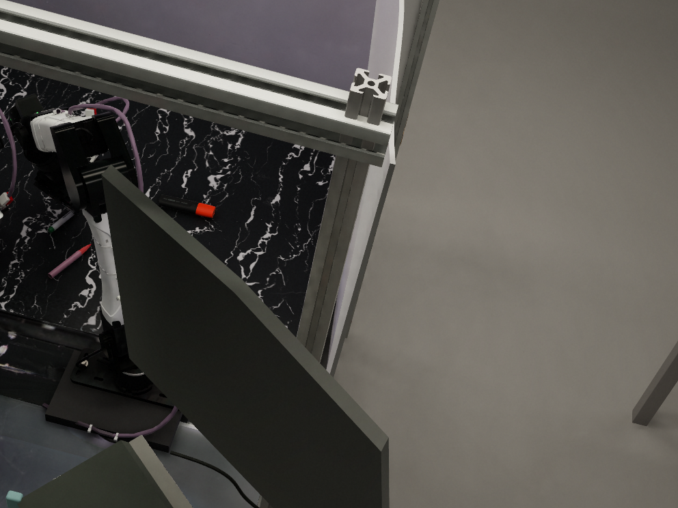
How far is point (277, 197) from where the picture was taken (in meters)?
2.159

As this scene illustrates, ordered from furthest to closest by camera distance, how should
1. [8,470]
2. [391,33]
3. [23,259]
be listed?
[23,259] > [8,470] > [391,33]

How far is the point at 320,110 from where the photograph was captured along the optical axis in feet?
2.994

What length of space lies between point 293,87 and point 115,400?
0.994 meters

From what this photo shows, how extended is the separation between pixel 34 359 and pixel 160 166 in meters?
0.500

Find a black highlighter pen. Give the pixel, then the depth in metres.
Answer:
(192,206), 2.089 metres

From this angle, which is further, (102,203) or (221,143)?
(221,143)

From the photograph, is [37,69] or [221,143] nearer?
[37,69]

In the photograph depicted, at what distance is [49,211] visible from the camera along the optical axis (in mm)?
2050

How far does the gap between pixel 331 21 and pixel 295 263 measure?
50.0 cm

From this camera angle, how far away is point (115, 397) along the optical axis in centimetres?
179.3

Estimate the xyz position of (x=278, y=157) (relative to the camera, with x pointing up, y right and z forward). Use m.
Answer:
(0.194, -0.122, 2.231)

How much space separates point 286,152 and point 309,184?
0.311ft

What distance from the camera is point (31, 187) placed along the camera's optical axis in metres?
2.081

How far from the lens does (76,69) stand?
3.084 ft

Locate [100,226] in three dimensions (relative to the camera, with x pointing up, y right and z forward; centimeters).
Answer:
(4.0, -34.5, 160.5)

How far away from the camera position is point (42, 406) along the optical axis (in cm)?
178.5

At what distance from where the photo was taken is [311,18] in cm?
219.6
